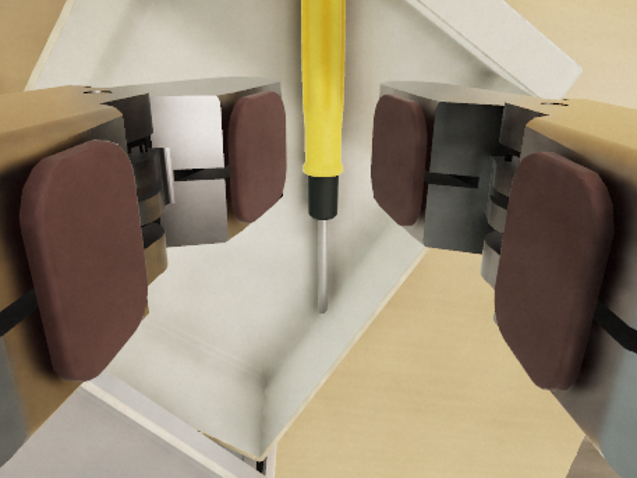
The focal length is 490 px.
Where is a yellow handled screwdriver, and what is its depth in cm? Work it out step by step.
Location: (321, 194)
Endpoints: (305, 144), (341, 144)
Size in pixels = 341 - 305 = 36 px
Physical size: about 1.7 cm
Depth = focal length * physical size / size in pixels = 490 * 1.7 / 36 = 23.1 cm
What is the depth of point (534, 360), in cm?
6.6
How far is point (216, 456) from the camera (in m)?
0.229
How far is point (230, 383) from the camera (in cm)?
27.7
